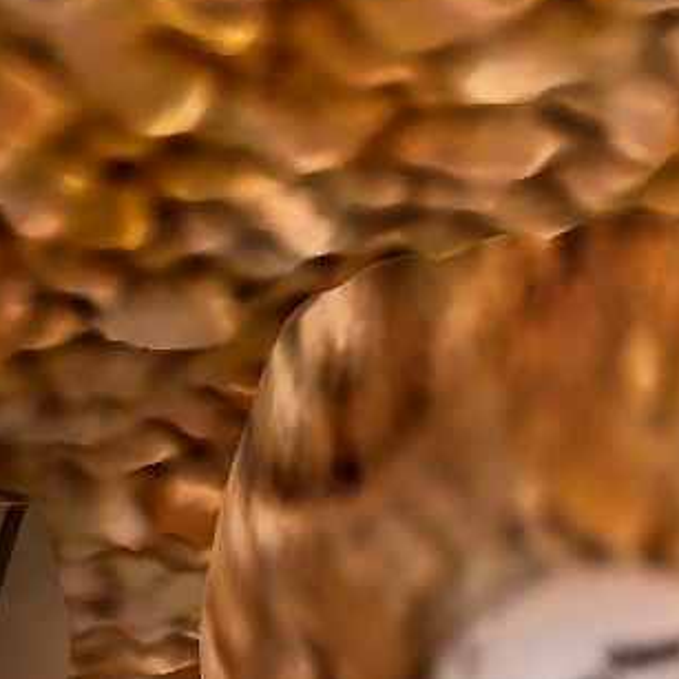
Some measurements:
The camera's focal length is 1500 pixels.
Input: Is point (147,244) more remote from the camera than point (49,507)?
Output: no
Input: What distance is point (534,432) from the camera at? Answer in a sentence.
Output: In camera coordinates, point (534,432) has a depth of 11.4 centimetres.
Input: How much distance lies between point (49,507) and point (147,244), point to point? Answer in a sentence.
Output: The segment joining point (49,507) and point (147,244) has a length of 4.0 centimetres.
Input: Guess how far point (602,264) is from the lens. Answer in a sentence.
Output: From the look of it, point (602,264) is 11.9 centimetres from the camera.
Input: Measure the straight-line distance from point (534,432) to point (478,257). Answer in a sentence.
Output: Between point (534,432) and point (478,257), the distance is 1.7 centimetres.
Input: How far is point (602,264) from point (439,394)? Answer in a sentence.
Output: The actual distance between point (602,264) and point (439,394) is close to 1.7 centimetres.
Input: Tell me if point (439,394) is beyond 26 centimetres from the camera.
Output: no
